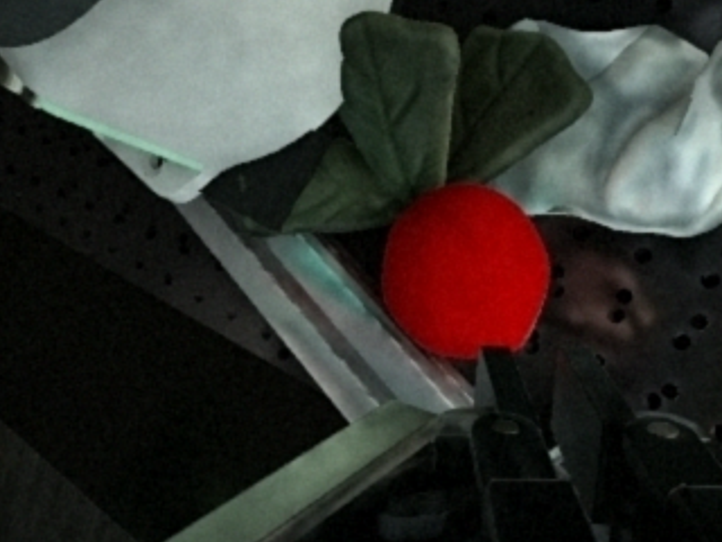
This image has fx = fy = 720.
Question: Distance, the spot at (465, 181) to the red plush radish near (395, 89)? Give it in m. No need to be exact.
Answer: 0.05 m

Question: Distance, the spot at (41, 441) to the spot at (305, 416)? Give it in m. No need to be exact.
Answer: 0.21 m

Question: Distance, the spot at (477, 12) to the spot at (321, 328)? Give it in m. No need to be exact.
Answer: 0.16 m

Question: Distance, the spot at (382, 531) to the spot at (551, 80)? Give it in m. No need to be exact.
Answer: 0.22 m

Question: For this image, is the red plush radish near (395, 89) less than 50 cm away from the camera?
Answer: yep

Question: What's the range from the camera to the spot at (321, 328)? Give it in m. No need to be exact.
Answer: 0.32 m

